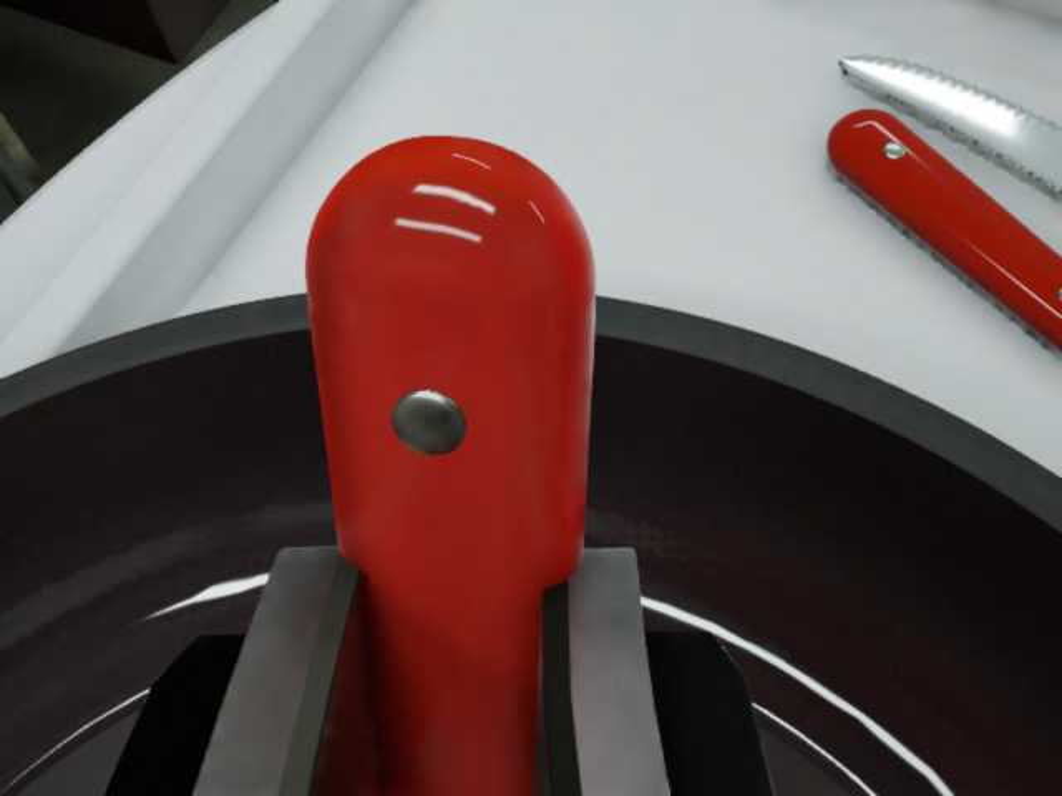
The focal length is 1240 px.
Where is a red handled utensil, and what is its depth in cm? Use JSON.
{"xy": [448, 460], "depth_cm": 8.0}
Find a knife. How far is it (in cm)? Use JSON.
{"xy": [979, 125], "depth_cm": 28.8}
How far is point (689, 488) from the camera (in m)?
0.227
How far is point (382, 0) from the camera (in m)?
0.316
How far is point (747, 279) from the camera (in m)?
0.279
